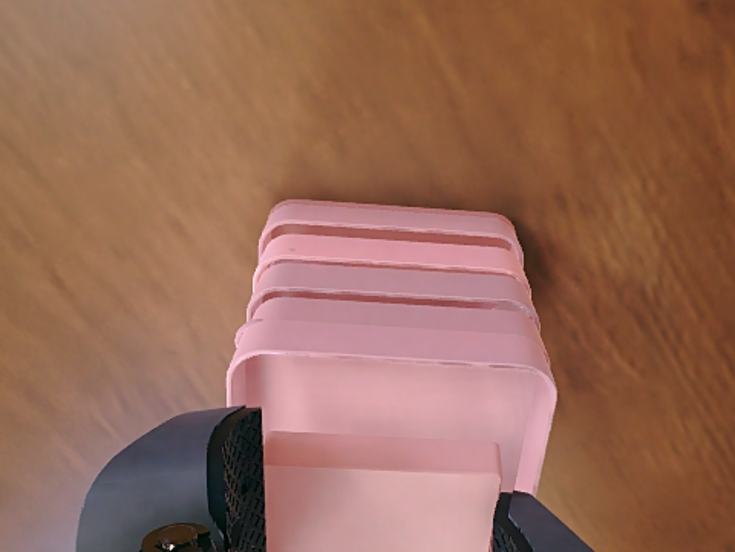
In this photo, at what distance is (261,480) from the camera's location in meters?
0.148

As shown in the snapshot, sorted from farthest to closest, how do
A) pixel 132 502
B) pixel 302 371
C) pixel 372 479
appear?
pixel 302 371, pixel 372 479, pixel 132 502

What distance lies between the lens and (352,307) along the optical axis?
0.595 ft

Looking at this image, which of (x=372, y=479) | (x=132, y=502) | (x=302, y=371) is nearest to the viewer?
(x=132, y=502)

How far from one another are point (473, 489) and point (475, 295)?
0.044 meters

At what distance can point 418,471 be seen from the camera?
155mm

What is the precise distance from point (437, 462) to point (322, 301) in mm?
43

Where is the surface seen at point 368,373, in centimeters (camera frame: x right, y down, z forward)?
(0.0, 1.9, 17.7)

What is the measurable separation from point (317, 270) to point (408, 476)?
5.3 cm

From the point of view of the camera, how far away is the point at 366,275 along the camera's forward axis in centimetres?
19.0

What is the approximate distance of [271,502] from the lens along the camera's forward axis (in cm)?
15.9

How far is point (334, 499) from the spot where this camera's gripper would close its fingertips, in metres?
0.018

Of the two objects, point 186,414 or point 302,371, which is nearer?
point 186,414

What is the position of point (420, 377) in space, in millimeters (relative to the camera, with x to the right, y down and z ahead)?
(10, 20, 178)

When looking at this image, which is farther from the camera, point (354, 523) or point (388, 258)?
point (388, 258)

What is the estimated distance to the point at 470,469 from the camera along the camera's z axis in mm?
155

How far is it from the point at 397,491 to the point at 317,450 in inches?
0.61

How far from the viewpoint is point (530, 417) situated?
0.594 feet

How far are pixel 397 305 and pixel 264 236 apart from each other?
4.0cm

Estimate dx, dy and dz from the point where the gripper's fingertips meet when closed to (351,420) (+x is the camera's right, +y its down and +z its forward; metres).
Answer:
(-0.006, -0.017, 0.011)

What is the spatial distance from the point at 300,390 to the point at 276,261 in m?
0.031

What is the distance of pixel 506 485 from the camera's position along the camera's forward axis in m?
0.193

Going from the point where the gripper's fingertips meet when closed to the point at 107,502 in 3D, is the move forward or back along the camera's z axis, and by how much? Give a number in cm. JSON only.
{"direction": "back", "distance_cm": 4.8}

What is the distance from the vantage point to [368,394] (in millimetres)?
180

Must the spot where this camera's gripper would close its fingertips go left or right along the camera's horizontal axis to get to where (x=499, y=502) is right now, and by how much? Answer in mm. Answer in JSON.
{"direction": "right", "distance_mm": 20}

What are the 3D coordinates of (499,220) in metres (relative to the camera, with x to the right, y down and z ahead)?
(0.031, -0.013, 0.212)

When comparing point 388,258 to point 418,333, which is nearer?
point 418,333
